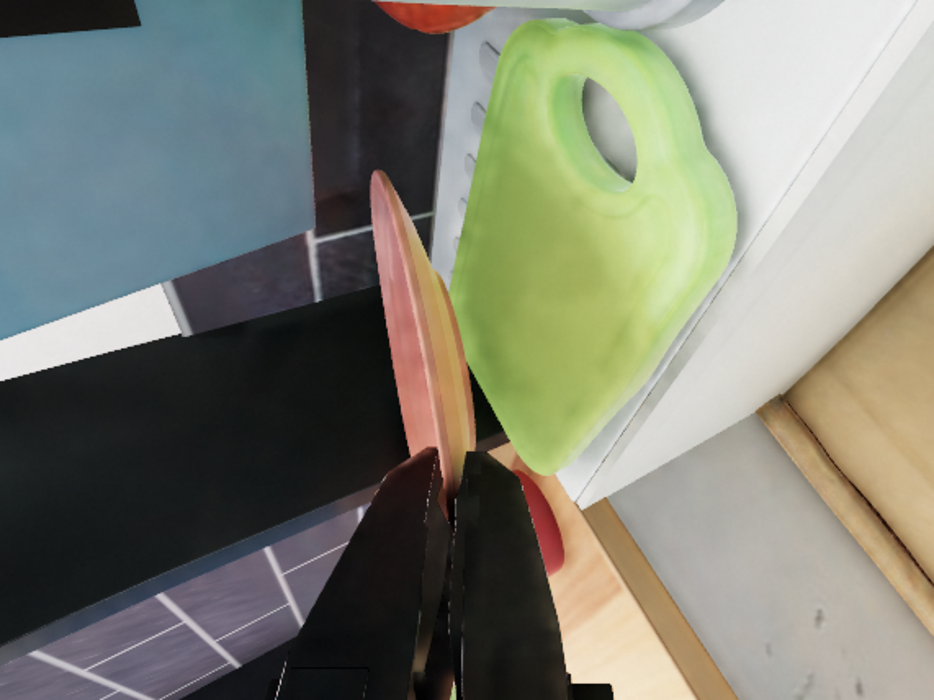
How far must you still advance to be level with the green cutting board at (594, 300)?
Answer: 0.034 m.
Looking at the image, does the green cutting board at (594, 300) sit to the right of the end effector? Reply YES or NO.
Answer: YES.
